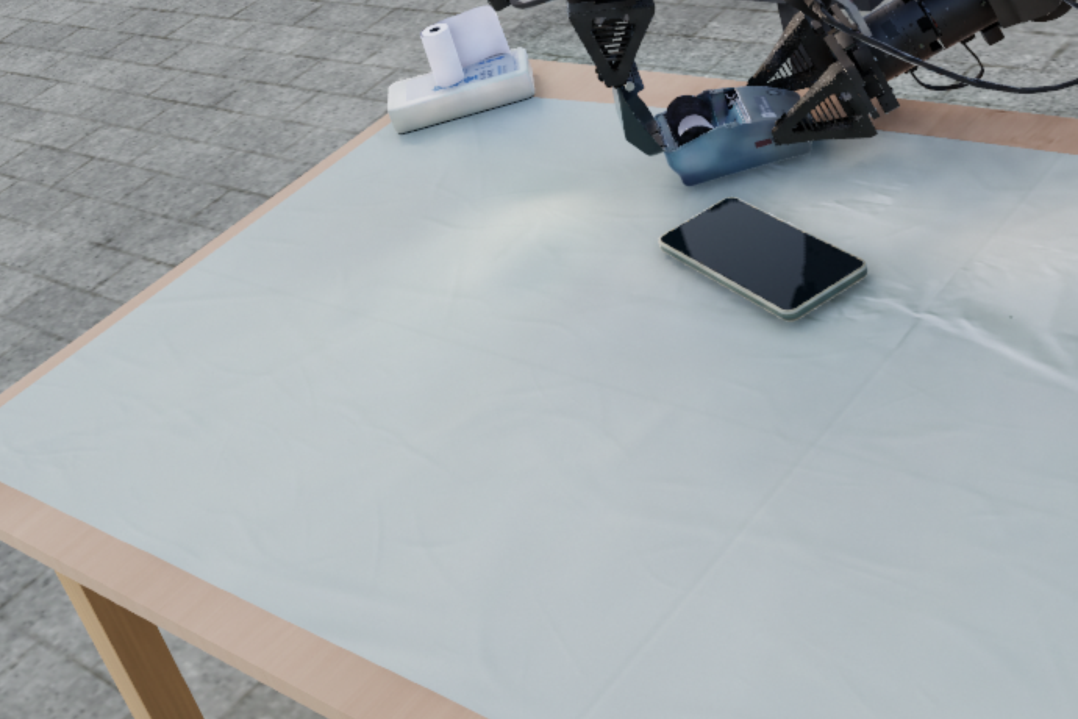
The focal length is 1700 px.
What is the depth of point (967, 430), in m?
1.073
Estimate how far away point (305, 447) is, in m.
1.269
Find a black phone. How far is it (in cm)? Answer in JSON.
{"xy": [797, 275], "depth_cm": 125.4}
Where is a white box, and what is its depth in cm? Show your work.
Pixel: (452, 102)
Edge pixels: (387, 112), (532, 71)
Size in pixels = sqrt((532 - 387)^2 + (112 - 71)^2) = 151 px
Physical size ≈ 14.8 cm
Depth = focal length * physical size / size in pixels = 1700 * 14.8 / 151 = 166.6 cm
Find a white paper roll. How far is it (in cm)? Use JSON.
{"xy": [463, 41], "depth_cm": 169.9}
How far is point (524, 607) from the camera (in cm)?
105.2
